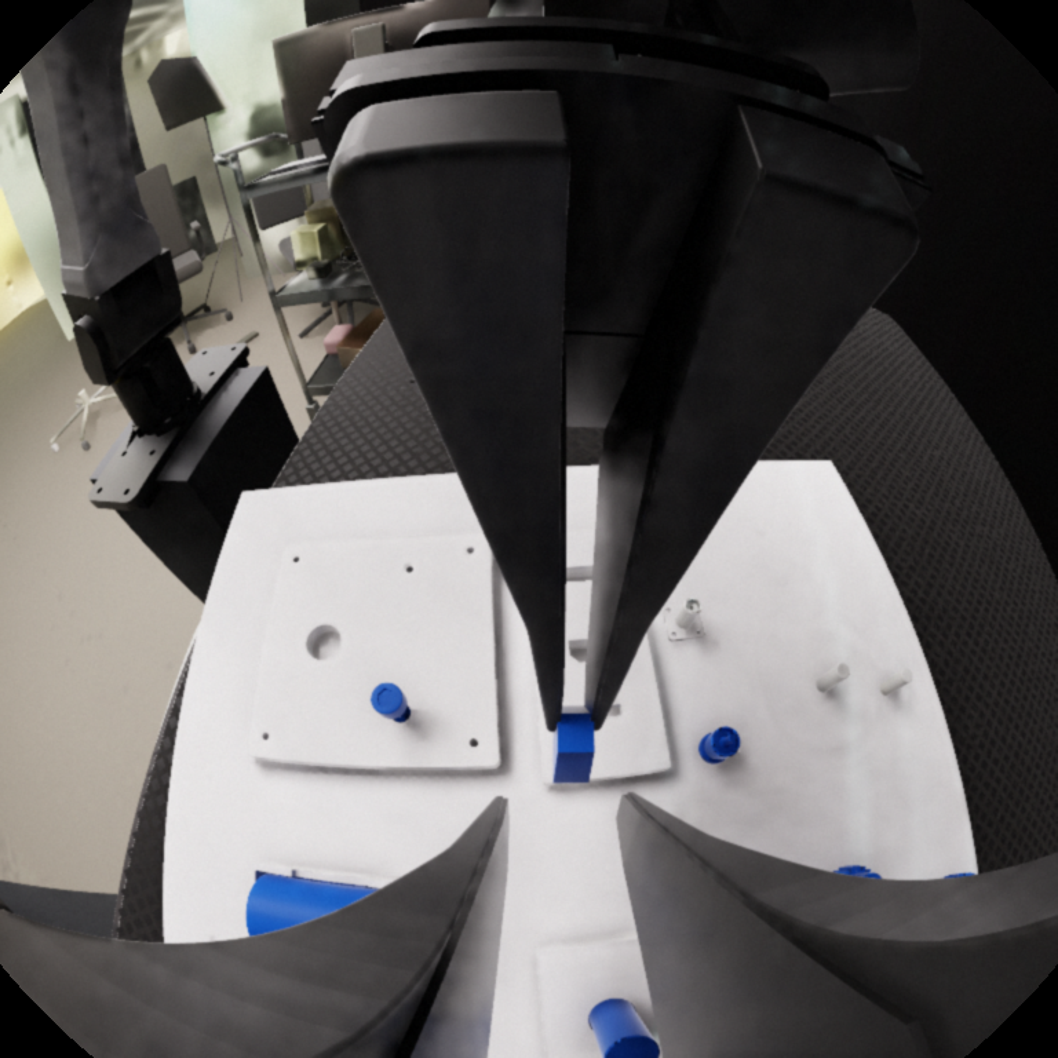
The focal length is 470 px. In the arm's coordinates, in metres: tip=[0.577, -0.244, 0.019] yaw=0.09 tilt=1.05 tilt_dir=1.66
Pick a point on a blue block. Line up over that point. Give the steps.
Blue block: pixel (568, 732)
Spot straight below the gripper: (551, 817)
Offset right in the picture ≈ 0.001 m
Offset up in the picture ≈ 0.018 m
Picture right, in the arm's axes = (cos(yaw), sin(yaw)) = (cos(0.09), sin(0.09)) = (0.996, 0.090)
Picture up, in the arm's axes = (-sin(yaw), cos(yaw)) = (-0.090, 0.996)
Move = offset right × picture right + offset up × picture up = 0.001 × (0.996, 0.090) + 0.018 × (-0.090, 0.996) = (-0.001, 0.018) m
Target = tip + move = (0.577, -0.244) + (-0.001, 0.018) = (0.576, -0.226) m
Distance to move = √((-0.001)² + 0.018²) = 0.018 m
Lined up already (within 0.02 m)? 0.018 < 0.02, so yes
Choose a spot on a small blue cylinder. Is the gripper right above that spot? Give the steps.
Small blue cylinder: pixel (397, 701)
Spot straight below the gripper: (551, 817)
Offset right in the picture ≈ -0.056 m
Offset up in the picture ≈ 0.039 m
Picture right, in the arm's axes = (cos(yaw), sin(yaw)) = (cos(0.09), sin(0.09)) = (0.996, 0.090)
Picture up, in the arm's axes = (-sin(yaw), cos(yaw)) = (-0.090, 0.996)
Move = offset right × picture right + offset up × picture up = -0.056 × (0.996, 0.090) + 0.039 × (-0.090, 0.996) = (-0.059, 0.034) m
Target = tip + move = (0.577, -0.244) + (-0.059, 0.034) = (0.518, -0.210) m
Distance to move = √((-0.059)² + 0.034²) = 0.068 m
Lined up (within 0.02 m)? 0.068 ≥ 0.02, so no
